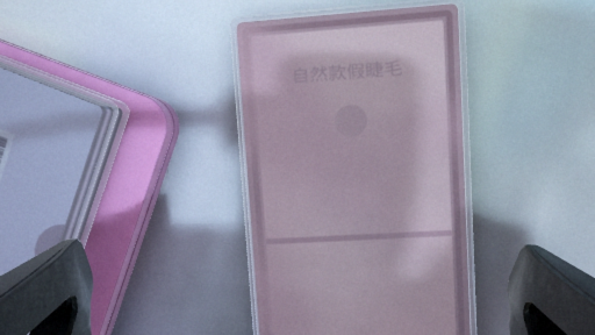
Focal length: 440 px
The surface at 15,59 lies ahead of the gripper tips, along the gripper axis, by 2.9 inches.
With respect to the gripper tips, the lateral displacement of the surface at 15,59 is 3.7 inches left.
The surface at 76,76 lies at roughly 5.8 inches from the camera.
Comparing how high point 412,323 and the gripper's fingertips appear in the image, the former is lower.
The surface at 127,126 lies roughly 3.2 inches from the fingertips.
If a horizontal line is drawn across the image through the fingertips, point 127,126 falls above it.
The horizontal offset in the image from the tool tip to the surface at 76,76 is 2.9 inches left.
